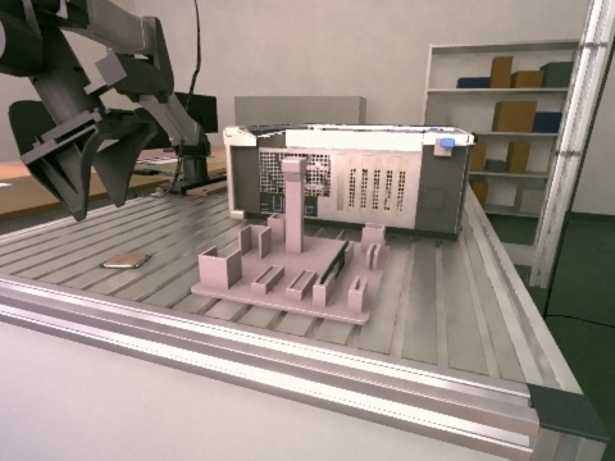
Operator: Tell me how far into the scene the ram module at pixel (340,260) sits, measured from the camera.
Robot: 0.440 m
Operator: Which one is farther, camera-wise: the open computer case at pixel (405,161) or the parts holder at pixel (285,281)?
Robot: the open computer case
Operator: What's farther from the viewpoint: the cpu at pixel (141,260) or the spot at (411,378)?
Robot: the cpu at pixel (141,260)
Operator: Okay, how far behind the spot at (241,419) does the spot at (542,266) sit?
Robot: 0.280 m
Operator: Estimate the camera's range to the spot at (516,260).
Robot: 0.641 m
